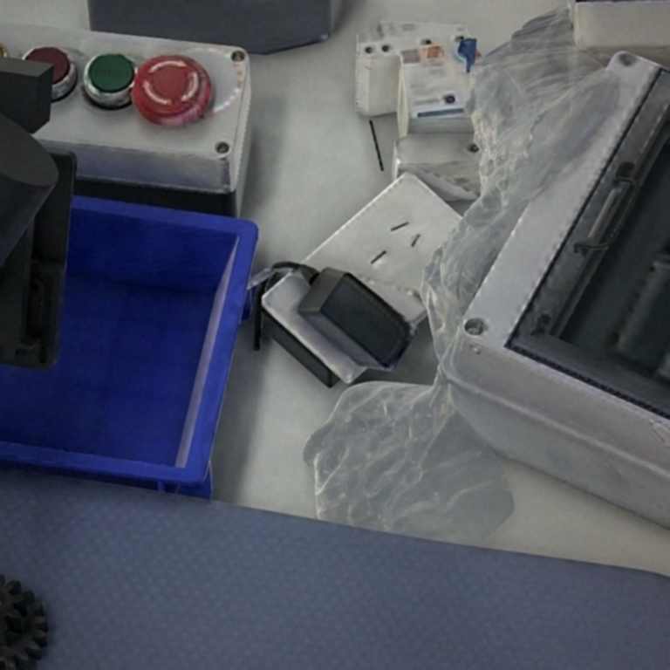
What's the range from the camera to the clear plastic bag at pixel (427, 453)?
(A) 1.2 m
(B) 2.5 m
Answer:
A
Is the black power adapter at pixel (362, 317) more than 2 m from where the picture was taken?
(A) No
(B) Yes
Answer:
A
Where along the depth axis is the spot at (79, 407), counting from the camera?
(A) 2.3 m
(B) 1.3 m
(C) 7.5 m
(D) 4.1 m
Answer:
B
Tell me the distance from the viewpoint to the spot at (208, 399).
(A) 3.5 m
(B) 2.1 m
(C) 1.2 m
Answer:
C
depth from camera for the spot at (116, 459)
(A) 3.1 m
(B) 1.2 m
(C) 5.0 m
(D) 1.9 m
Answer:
B
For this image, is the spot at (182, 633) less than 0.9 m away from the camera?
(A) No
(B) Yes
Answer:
A
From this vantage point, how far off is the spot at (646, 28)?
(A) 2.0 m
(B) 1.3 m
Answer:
B
